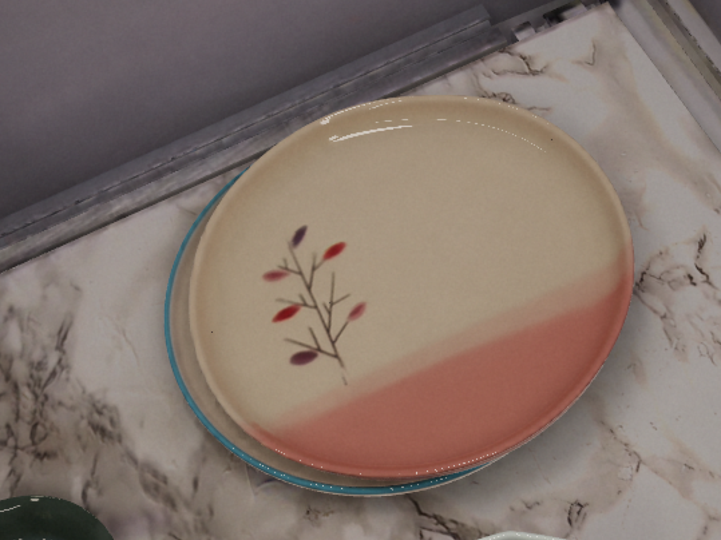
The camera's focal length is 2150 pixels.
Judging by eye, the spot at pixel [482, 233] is 1009 millimetres from the camera.
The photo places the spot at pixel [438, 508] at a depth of 964 millimetres.
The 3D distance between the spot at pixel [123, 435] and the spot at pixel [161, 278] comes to 87 millimetres.
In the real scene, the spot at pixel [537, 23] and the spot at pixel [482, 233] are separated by 199 millimetres, point to point.
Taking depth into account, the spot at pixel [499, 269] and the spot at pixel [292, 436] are 124 millimetres apart.
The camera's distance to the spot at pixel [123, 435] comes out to 1004 millimetres.
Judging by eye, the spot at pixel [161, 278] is 1050 millimetres from the camera.
